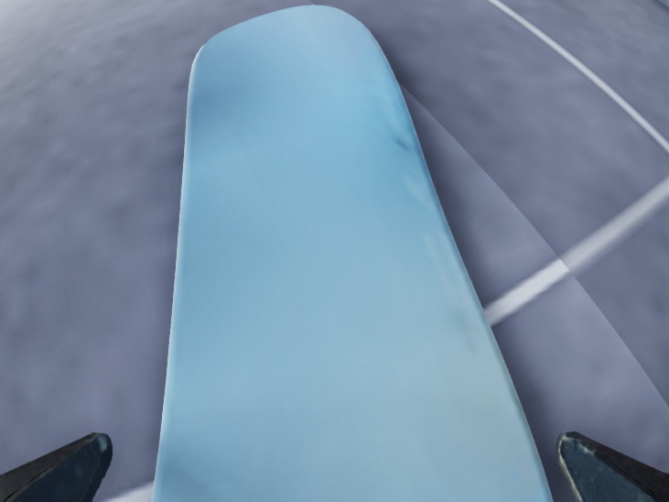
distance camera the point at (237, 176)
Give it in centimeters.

12.6 cm

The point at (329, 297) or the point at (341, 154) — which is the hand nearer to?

The point at (329, 297)

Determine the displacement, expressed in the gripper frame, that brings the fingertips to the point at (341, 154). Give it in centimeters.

Right by 0.2 cm, up by 6.2 cm, forward by 4.4 cm

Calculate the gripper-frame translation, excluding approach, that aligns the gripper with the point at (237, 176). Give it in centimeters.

Left by 2.8 cm, up by 5.6 cm

